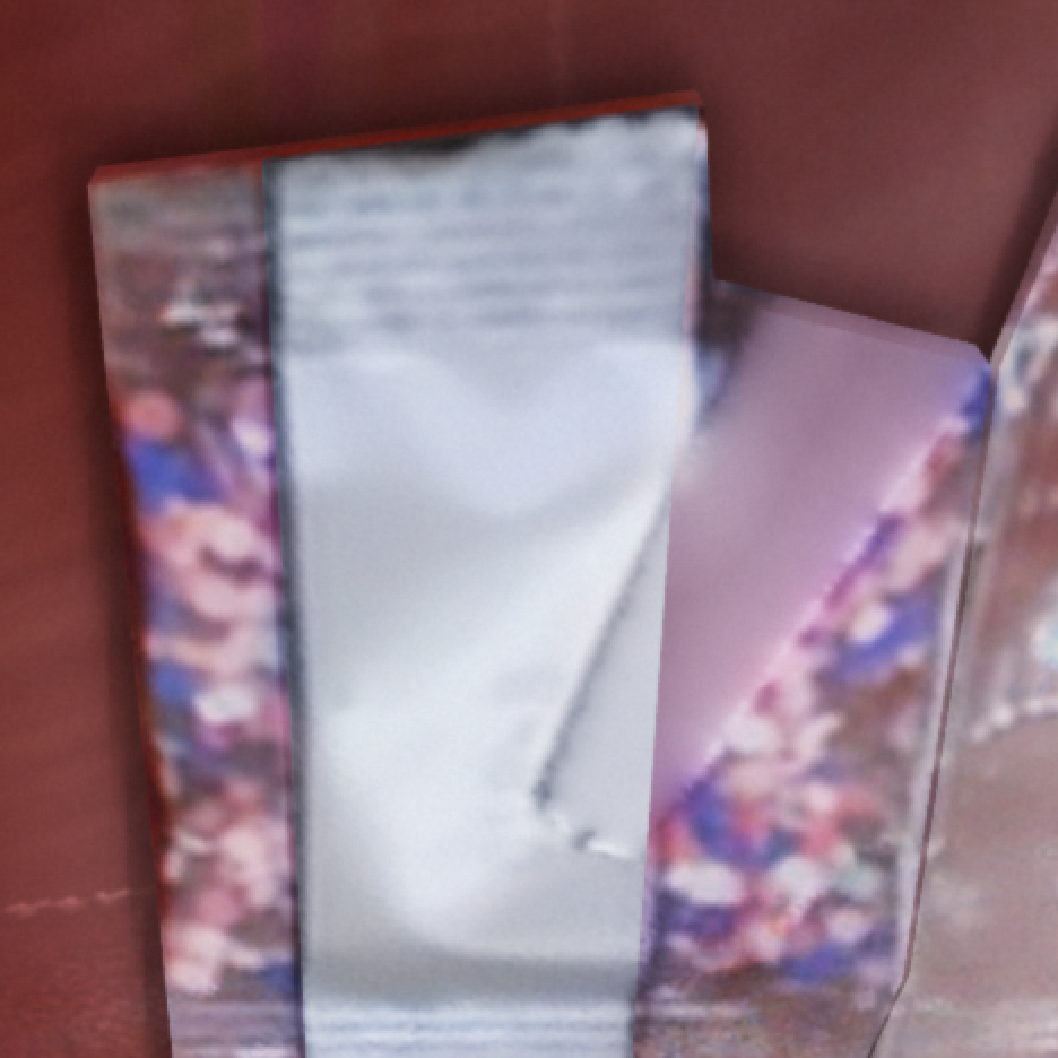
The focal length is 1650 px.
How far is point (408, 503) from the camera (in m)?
0.091
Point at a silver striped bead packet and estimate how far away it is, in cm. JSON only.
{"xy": [686, 749], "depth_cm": 10.1}
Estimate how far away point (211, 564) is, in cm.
9.4
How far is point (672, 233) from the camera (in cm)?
8.3
